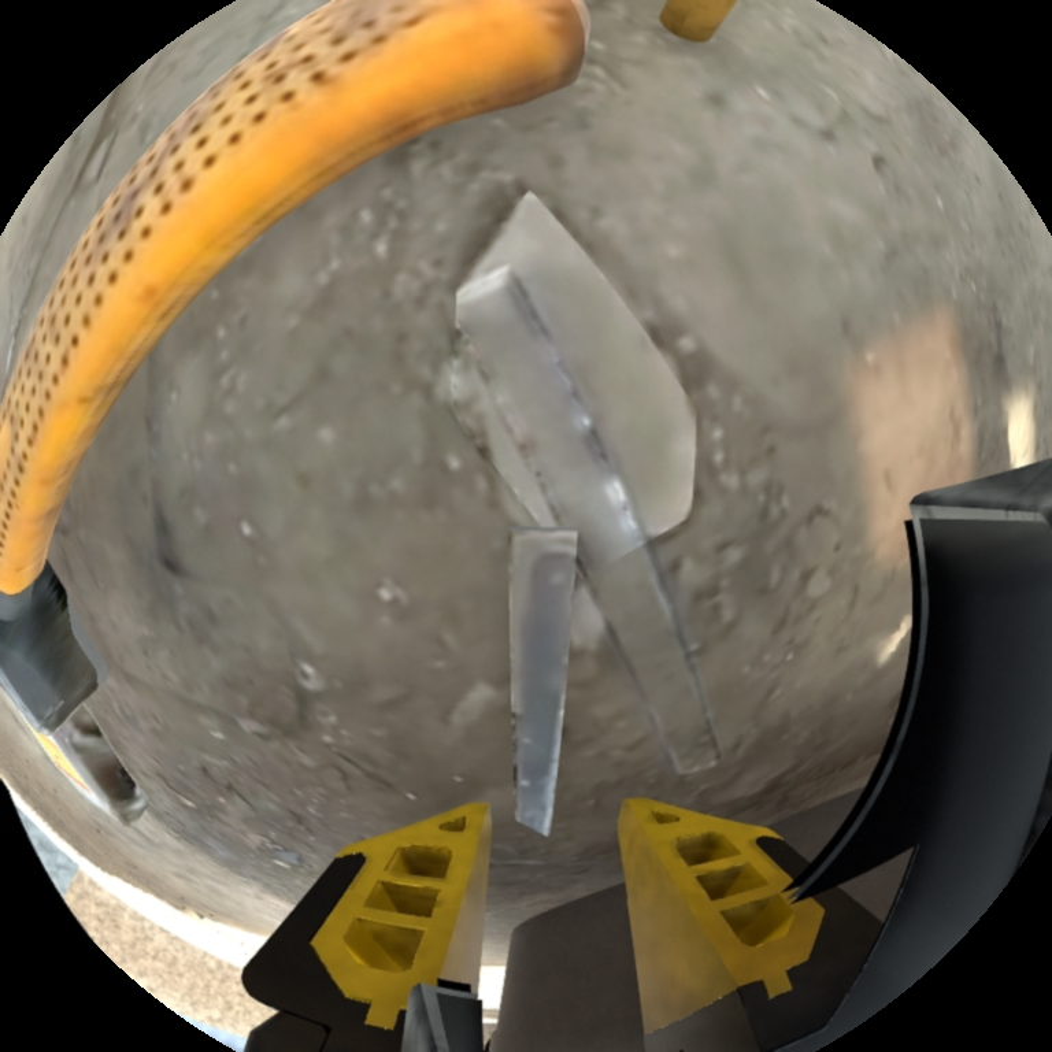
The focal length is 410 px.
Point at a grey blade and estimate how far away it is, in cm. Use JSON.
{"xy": [541, 602], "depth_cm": 7.4}
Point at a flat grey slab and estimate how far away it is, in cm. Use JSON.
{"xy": [555, 443], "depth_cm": 6.5}
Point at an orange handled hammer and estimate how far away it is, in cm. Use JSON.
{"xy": [265, 141], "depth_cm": 2.7}
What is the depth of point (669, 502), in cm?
6.9
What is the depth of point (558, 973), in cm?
10.5
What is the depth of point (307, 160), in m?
0.033
